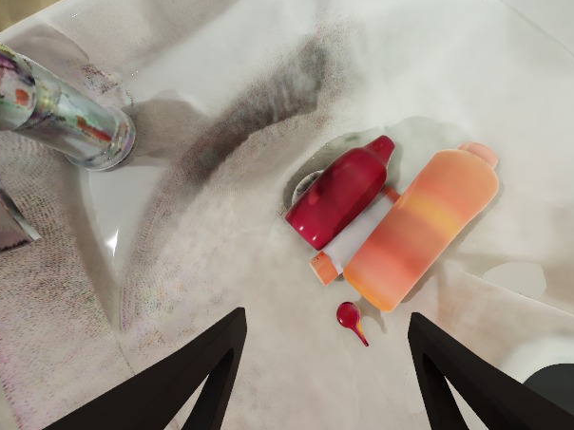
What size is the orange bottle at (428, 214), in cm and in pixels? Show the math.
True span ≈ 21.2 cm
Edge pixels: (359, 292), (488, 148)
Span in pixels = sqrt((488 - 359)^2 + (292 - 148)^2) = 193 px
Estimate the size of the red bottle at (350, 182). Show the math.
True span ≈ 17.7 cm
Edge pixels: (299, 234), (392, 141)
Span in pixels = sqrt((392 - 299)^2 + (234 - 141)^2) = 132 px
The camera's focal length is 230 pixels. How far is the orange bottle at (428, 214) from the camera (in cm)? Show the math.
Distance from the camera = focal length * true span / span in pixels = 230 * 21.2 / 193 = 25.3 cm
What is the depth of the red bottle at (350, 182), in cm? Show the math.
Distance from the camera = focal length * true span / span in pixels = 230 * 17.7 / 132 = 30.8 cm
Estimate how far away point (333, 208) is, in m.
0.30
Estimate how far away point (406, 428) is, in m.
0.23
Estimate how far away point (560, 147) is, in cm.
23.1
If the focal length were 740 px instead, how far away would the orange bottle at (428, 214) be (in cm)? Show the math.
Distance from the camera = focal length * true span / span in pixels = 740 * 21.2 / 193 = 81.3 cm
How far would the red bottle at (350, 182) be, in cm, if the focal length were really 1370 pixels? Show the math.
Distance from the camera = focal length * true span / span in pixels = 1370 * 17.7 / 132 = 183.7 cm
